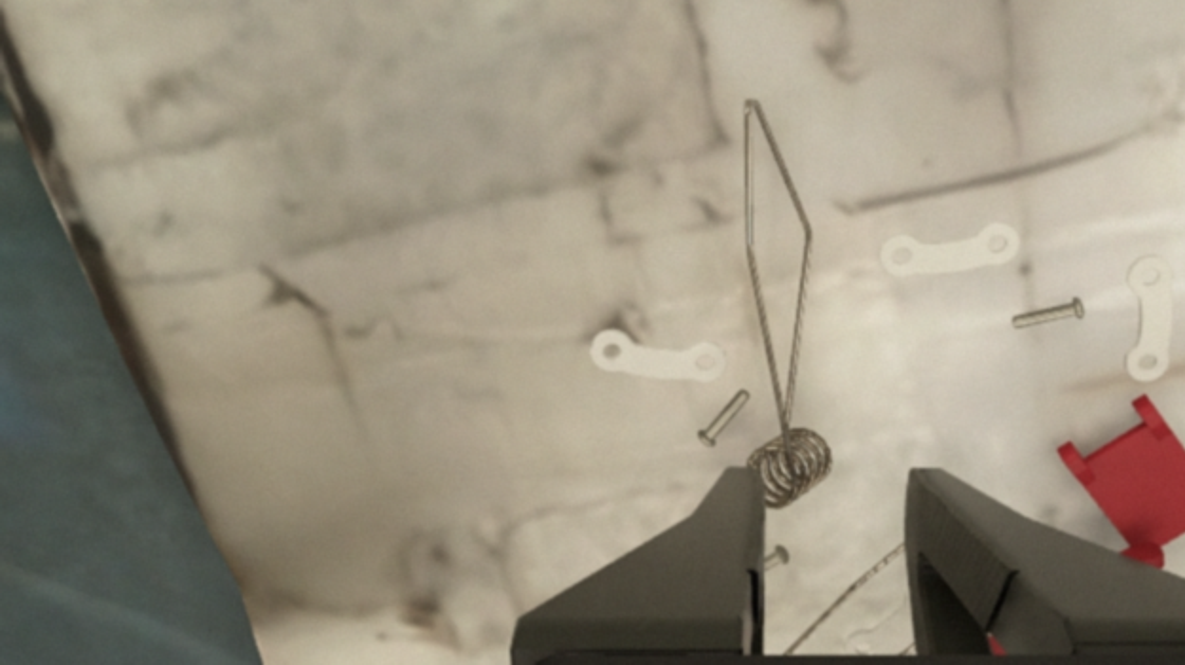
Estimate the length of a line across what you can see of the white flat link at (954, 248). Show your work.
True size ≈ 2.2 cm
Edge pixels: (879, 258), (1019, 241)
Apparent size = √((1019 - 879)² + (258 - 241)²) = 141 px
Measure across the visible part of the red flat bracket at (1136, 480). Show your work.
True size ≈ 1.7 cm
Edge pixels: (1100, 507), (1184, 447)
Apparent size = √((1184 - 1100)² + (507 - 447)²) = 103 px
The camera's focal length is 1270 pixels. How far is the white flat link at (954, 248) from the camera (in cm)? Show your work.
Depth = focal length · true size / apparent size = 1270 · 2.2 / 141 = 19.8 cm
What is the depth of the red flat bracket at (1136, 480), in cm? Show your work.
Depth = focal length · true size / apparent size = 1270 · 1.7 / 103 = 21.0 cm
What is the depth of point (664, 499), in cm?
21.3
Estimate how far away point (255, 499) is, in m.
0.211
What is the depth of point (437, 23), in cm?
18.4
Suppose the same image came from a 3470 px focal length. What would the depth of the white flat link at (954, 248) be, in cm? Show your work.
Depth = focal length · true size / apparent size = 3470 · 2.2 / 141 = 54.1 cm
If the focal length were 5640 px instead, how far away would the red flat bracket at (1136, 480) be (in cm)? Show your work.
Depth = focal length · true size / apparent size = 5640 · 1.7 / 103 = 93.1 cm
